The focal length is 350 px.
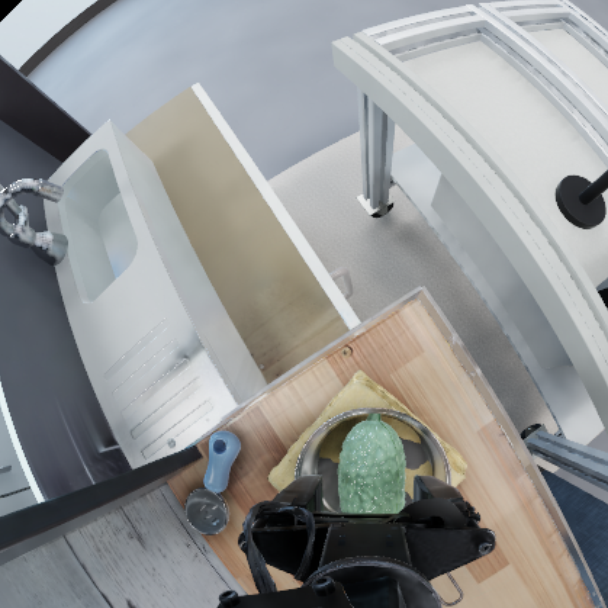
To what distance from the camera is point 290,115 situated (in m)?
0.907

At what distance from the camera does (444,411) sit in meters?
0.212

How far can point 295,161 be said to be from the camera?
867 millimetres

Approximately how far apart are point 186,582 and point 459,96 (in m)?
0.515

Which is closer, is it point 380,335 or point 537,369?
point 380,335

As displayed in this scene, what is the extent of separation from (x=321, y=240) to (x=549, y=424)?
0.693 metres

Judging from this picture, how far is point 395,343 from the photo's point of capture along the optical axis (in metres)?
0.228

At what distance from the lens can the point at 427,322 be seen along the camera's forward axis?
22.7 centimetres

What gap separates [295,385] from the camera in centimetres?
23.6

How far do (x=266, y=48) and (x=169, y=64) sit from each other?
1.336ft

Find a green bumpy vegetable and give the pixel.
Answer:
(364, 459)

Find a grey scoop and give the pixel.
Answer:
(212, 505)

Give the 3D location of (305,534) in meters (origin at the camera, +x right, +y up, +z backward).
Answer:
(-0.003, -0.084, -0.107)

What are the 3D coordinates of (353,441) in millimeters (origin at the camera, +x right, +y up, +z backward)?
(27, -79, -185)

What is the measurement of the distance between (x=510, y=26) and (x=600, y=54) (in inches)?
7.12

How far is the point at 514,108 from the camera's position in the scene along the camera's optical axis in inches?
11.93

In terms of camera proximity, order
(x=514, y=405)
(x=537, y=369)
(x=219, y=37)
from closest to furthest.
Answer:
1. (x=537, y=369)
2. (x=514, y=405)
3. (x=219, y=37)

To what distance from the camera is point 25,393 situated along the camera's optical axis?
0.181 m

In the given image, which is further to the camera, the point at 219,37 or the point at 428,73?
the point at 219,37
